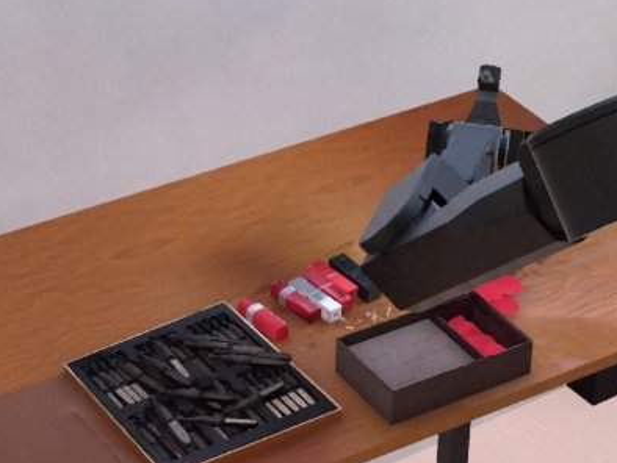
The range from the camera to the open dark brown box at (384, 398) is 7.9 ft.
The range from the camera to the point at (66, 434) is 7.8 ft.
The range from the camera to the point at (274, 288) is 8.5 ft.
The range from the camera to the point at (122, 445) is 7.8 ft.
